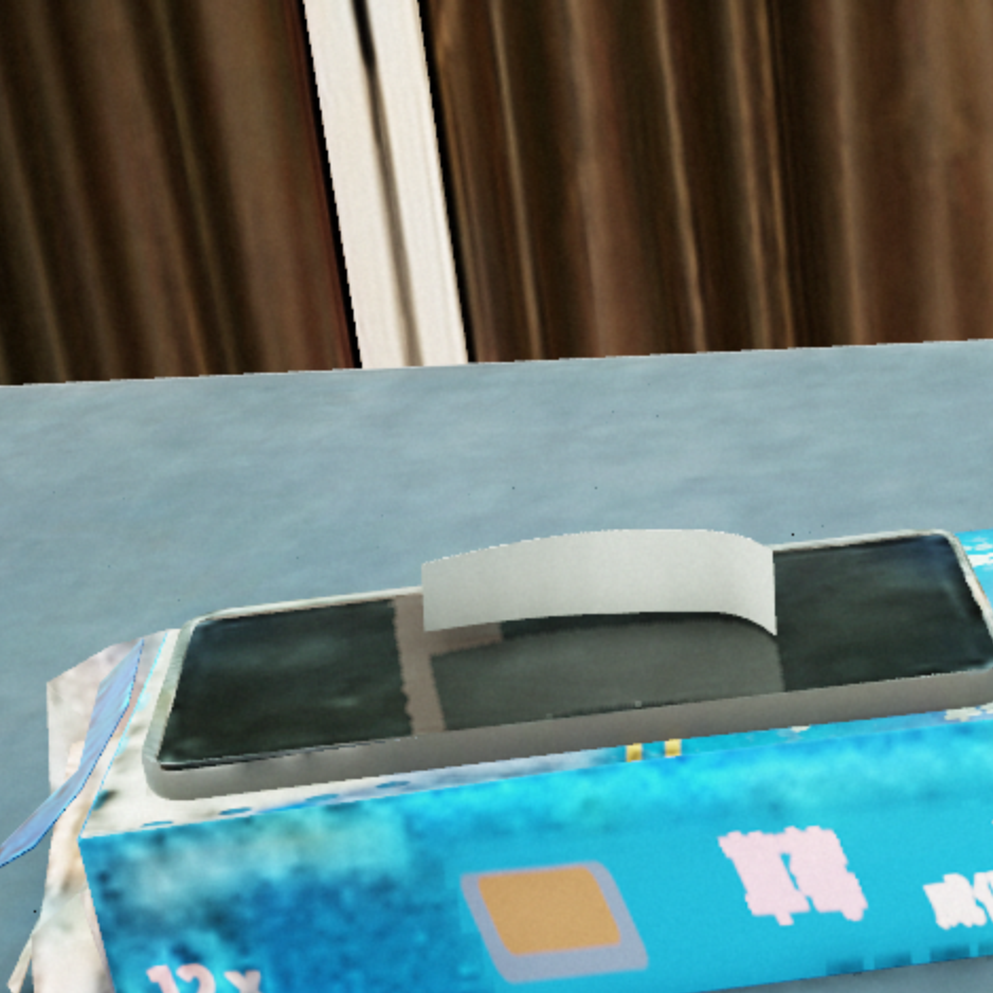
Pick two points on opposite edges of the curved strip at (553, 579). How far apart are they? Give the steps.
True size: about 7.0 cm
Opposite edges: (421, 578), (772, 582)
Apparent size = sqrt((772 - 421)^2 + (582 - 578)^2) = 351 px
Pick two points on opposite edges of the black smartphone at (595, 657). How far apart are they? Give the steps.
True size: about 16.6 cm
Opposite edges: (155, 710), (992, 611)
Apparent size = sqrt((992 - 155)^2 + (710 - 611)^2) = 843 px
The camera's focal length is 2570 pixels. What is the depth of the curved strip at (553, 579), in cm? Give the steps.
Depth = focal length * true size / apparent size = 2570 * 7.0 / 351 = 51.3 cm
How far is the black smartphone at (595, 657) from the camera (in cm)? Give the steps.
Depth = focal length * true size / apparent size = 2570 * 16.6 / 843 = 50.6 cm
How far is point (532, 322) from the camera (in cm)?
133.7
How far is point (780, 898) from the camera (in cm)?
48.5
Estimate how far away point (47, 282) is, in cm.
139.5
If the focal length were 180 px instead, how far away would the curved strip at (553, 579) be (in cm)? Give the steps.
Depth = focal length * true size / apparent size = 180 * 7.0 / 351 = 3.6 cm
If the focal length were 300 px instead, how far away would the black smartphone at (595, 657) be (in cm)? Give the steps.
Depth = focal length * true size / apparent size = 300 * 16.6 / 843 = 5.9 cm
